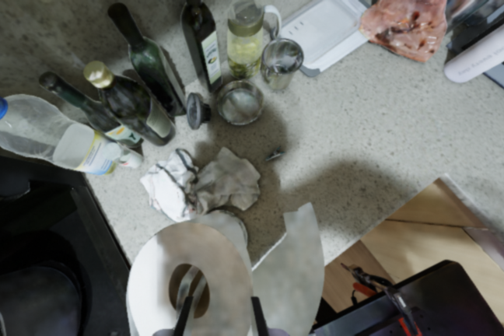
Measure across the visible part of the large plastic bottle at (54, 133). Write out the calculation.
Real size ≈ 9.5 cm
Endpoints: (46, 160), (61, 112)
Size in pixels = sqrt((61 - 46)^2 + (160 - 112)^2) = 50 px
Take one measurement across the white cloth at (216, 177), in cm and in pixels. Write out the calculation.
Real size ≈ 28.5 cm
Endpoints: (147, 190), (256, 170)
Size in pixels = sqrt((256 - 147)^2 + (190 - 170)^2) = 111 px
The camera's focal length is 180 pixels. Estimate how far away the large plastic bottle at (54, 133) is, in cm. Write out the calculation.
Depth = focal length * real size / size in pixels = 180 * 9.5 / 50 = 34.2 cm
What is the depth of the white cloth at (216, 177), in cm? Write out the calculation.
Depth = focal length * real size / size in pixels = 180 * 28.5 / 111 = 46.2 cm
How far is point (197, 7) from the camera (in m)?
0.321
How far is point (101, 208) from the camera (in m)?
0.482
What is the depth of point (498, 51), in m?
0.407
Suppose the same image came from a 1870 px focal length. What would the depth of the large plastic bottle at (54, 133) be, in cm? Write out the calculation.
Depth = focal length * real size / size in pixels = 1870 * 9.5 / 50 = 355.3 cm
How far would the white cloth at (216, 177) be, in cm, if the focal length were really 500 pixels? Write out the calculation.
Depth = focal length * real size / size in pixels = 500 * 28.5 / 111 = 128.4 cm
